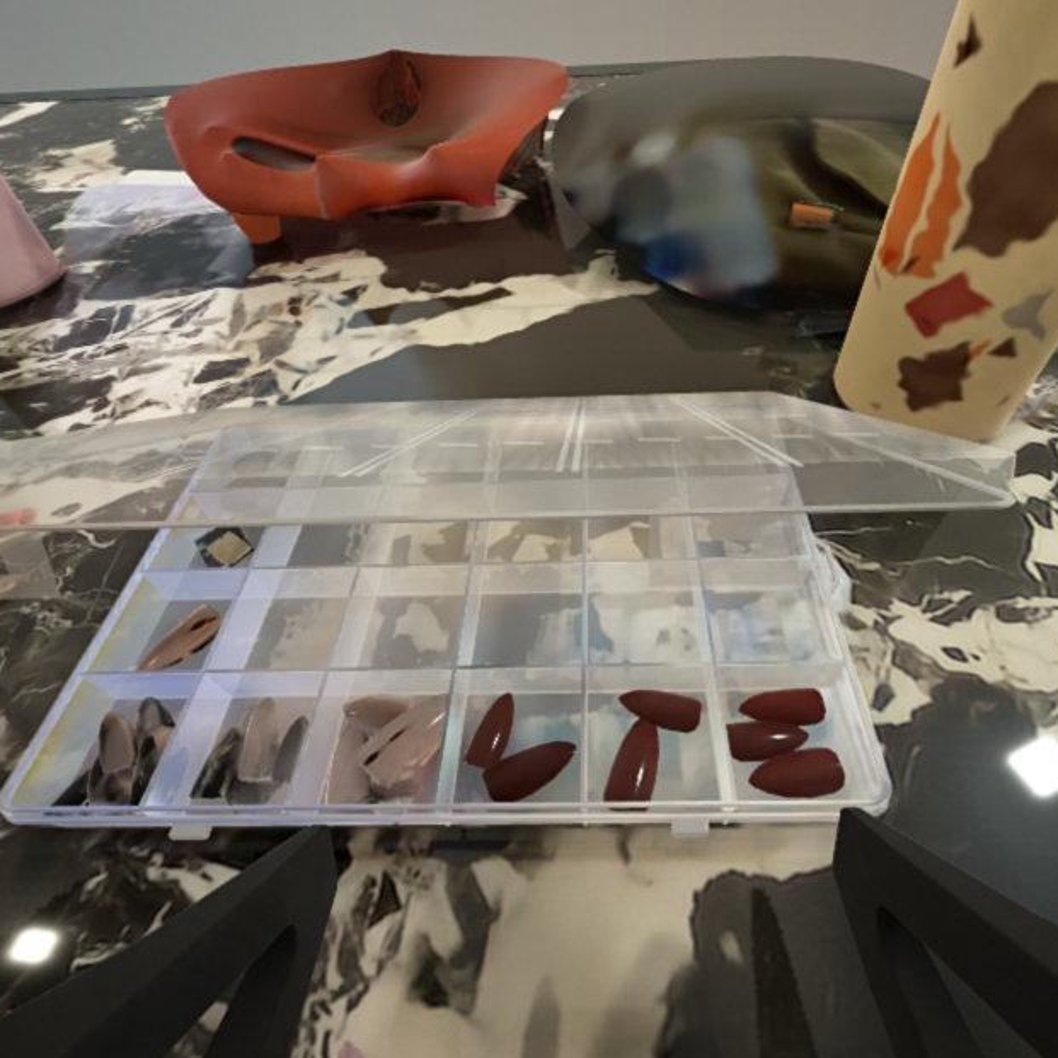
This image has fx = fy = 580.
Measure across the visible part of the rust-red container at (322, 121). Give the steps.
Physical span ~ 20.9 cm
Opposite edges: (184, 168), (551, 109)
Apparent span = sqrt((551 - 184)**2 + (168 - 109)**2) = 372 px
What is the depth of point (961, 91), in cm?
15.0
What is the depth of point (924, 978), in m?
0.08
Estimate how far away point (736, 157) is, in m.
0.27
